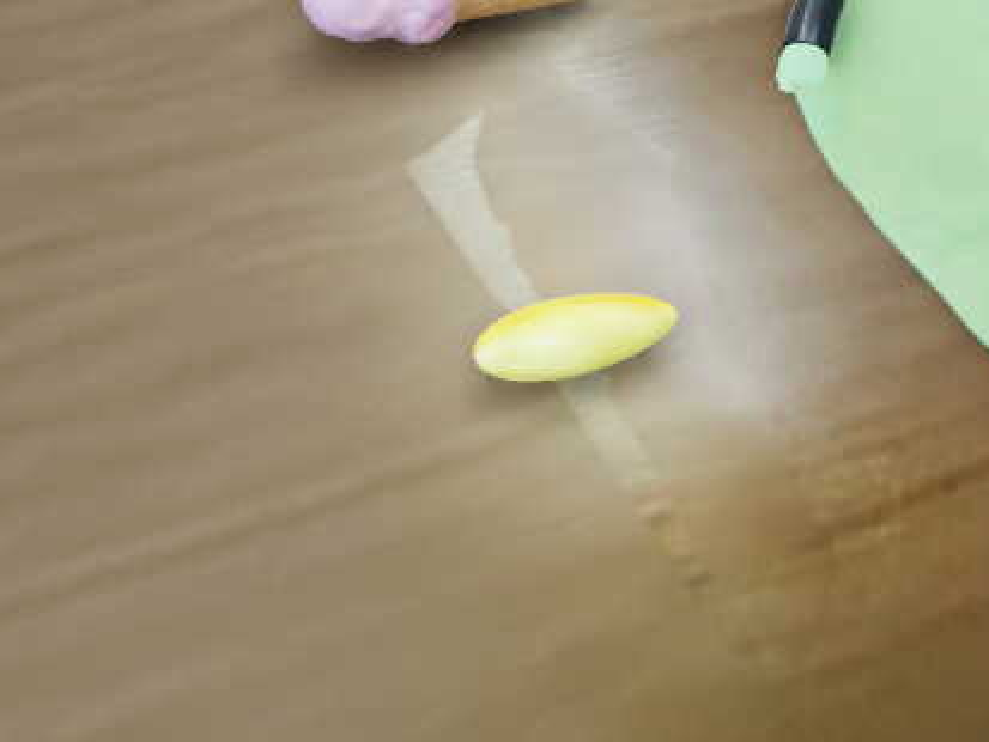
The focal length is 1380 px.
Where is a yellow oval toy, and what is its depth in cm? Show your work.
Pixel: (549, 326)
Opposite edges: (474, 355), (677, 315)
Span in pixels = √((677 - 474)² + (355 - 315)²) = 207 px
Physical span ≈ 5.9 cm
Depth = focal length × physical span / span in pixels = 1380 × 5.9 / 207 = 39.3 cm
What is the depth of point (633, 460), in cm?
38.1
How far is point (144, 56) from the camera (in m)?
0.48
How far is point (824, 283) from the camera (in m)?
0.42
